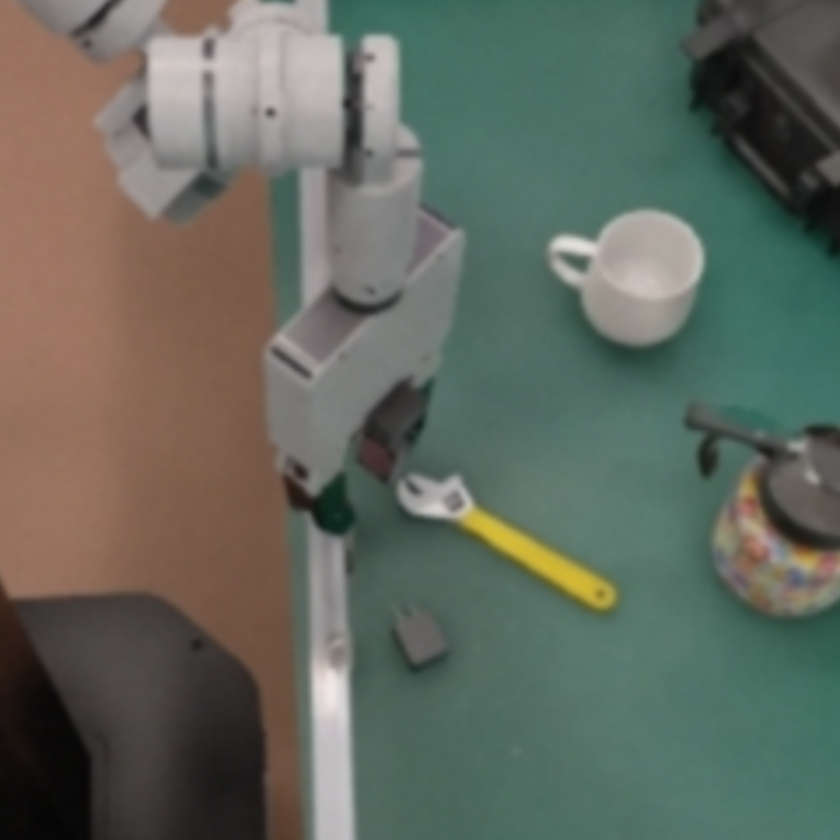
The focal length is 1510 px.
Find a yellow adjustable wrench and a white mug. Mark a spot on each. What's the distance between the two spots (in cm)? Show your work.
Yellow adjustable wrench: pixel (540, 558), depth ≈ 122.4 cm
White mug: pixel (656, 260), depth ≈ 131.3 cm
Offset across the image ≈ 28.6 cm
Depth offset = 131.3 − 122.4 = 8.9 cm
Distance = √(offset across the image² + depth offset²) = √(28.6² + 8.9²) = 30.0 cm
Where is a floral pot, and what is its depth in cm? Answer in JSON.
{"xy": [778, 544], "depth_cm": 112.7}
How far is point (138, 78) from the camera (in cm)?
106.9
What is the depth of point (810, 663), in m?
1.196
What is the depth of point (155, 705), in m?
1.697
